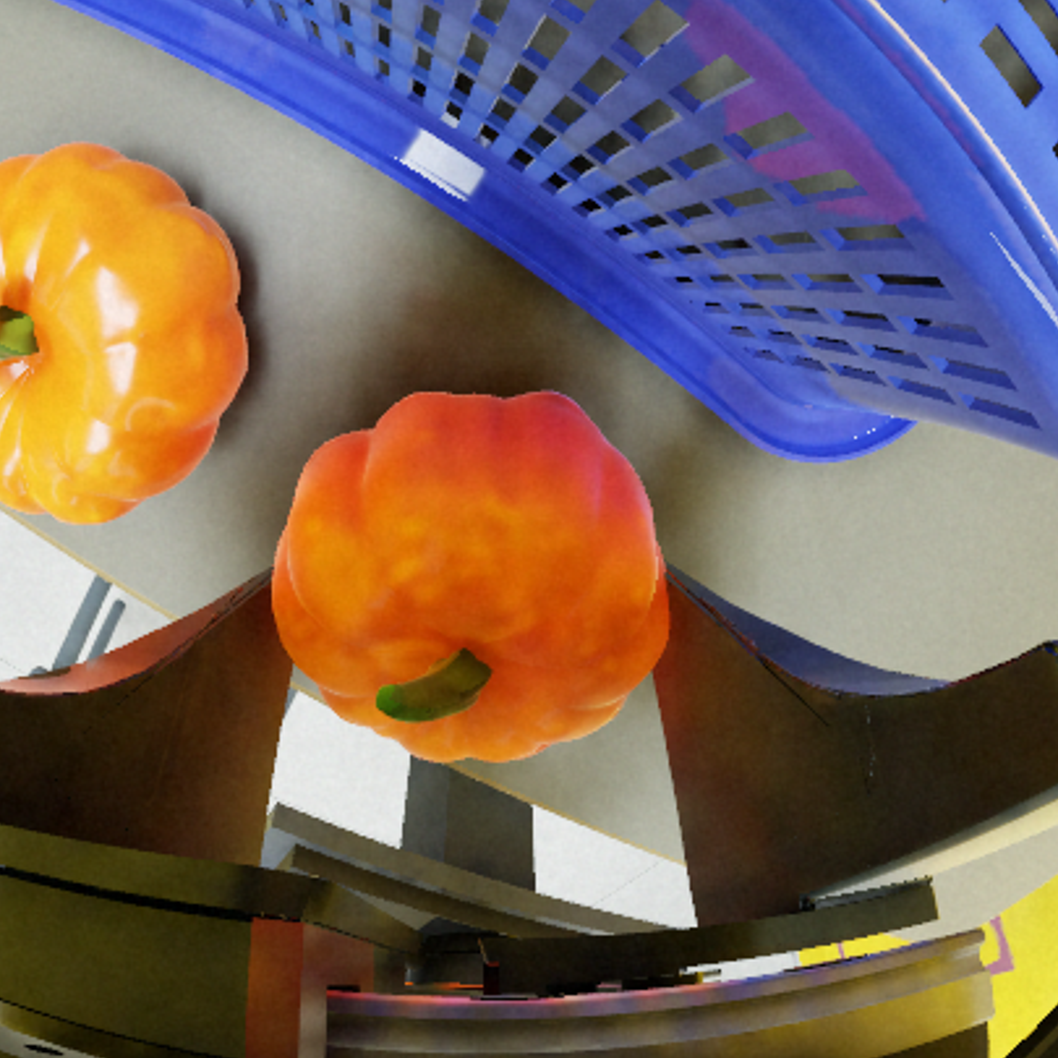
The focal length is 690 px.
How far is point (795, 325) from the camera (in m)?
0.10
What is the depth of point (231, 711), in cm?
11.0
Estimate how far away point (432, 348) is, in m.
0.15
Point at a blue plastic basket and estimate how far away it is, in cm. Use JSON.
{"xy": [960, 192], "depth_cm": 4.2}
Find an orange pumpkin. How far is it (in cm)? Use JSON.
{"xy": [474, 547], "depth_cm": 10.4}
